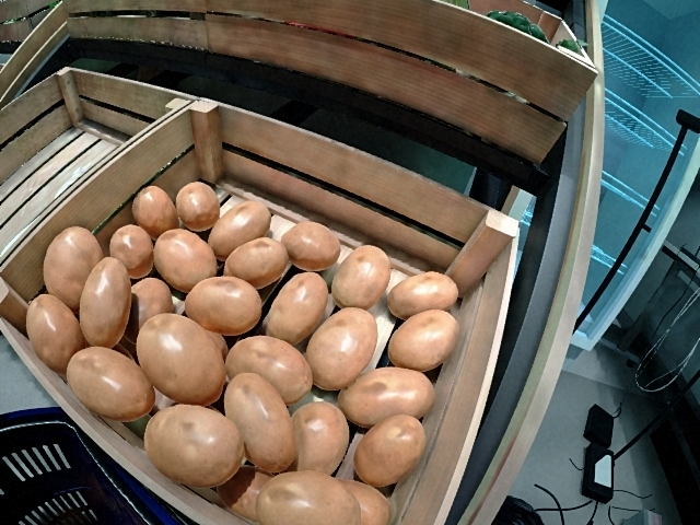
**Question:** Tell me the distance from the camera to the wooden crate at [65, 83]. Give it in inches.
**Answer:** 18.5

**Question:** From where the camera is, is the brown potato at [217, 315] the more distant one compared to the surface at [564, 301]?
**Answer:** Yes

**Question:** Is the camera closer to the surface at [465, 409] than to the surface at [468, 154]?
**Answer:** Yes

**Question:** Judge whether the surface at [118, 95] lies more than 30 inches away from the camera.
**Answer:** No

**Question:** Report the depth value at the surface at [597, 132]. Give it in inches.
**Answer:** 11.1

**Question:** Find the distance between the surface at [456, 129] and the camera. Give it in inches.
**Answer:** 13.1

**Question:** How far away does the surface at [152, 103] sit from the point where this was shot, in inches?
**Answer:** 17.6

